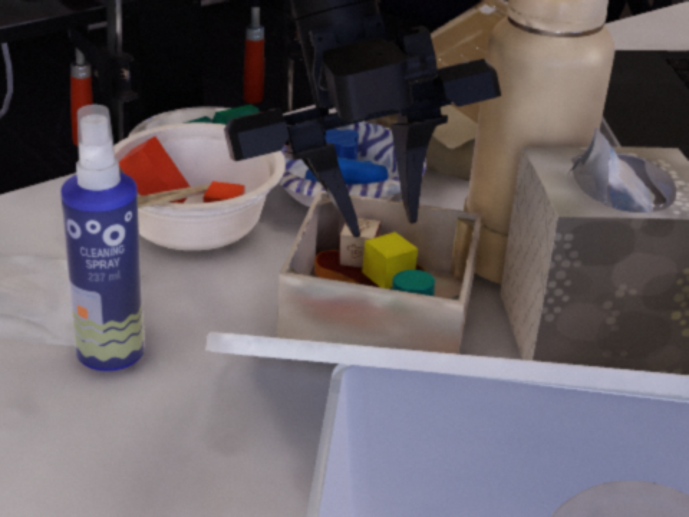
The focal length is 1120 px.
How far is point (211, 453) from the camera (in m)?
0.723
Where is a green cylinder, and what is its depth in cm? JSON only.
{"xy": [422, 286], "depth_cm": 77.6}
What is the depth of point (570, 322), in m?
0.763
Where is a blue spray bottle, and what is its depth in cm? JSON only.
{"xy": [94, 252], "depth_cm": 73.8}
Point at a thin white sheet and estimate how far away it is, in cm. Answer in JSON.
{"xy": [7, 289], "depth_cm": 87.6}
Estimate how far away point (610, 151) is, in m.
0.736
